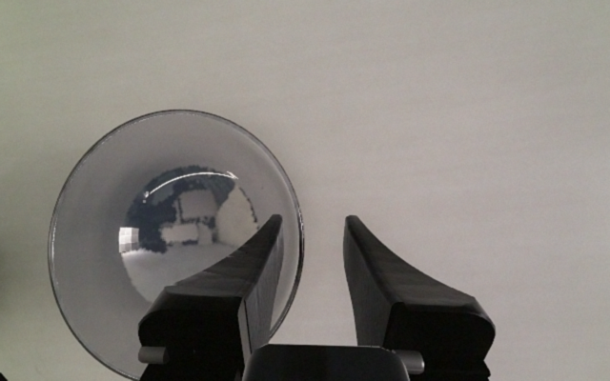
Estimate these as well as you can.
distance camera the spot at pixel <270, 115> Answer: 8.0 inches
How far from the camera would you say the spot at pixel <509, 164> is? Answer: 7.1 inches
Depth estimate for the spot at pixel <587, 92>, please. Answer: 7.0 inches
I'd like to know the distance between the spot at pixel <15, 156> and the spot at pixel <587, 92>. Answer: 18.4 inches
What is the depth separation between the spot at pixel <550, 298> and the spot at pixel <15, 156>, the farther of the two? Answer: 2.2 inches
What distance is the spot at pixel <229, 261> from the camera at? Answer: 3.2 inches
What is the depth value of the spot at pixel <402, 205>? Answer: 7.3 inches
